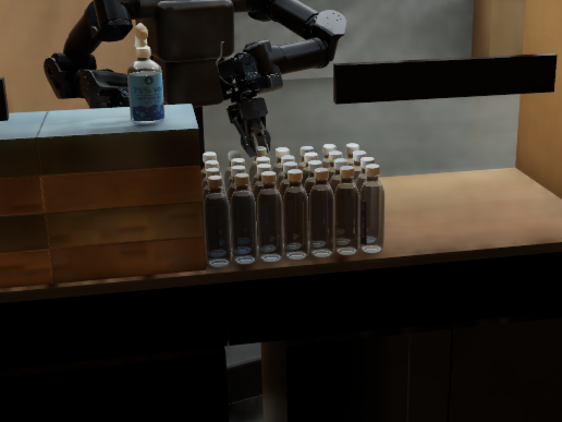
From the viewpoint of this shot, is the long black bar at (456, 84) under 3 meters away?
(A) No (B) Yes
(B) Yes
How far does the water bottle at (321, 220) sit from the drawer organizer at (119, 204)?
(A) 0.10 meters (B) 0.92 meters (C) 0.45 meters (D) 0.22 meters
(C) 0.45 meters
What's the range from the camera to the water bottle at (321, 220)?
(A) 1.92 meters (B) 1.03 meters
(A) 1.92 meters
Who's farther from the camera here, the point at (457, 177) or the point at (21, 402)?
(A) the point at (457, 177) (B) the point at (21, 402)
(A) the point at (457, 177)
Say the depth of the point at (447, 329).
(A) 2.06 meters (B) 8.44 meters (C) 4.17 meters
(A) 2.06 meters
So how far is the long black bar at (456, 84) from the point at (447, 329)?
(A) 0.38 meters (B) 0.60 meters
(B) 0.60 meters
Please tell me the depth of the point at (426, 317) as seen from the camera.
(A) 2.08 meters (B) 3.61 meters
(A) 2.08 meters
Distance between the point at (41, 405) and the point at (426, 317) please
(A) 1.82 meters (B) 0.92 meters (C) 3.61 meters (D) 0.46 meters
(B) 0.92 meters
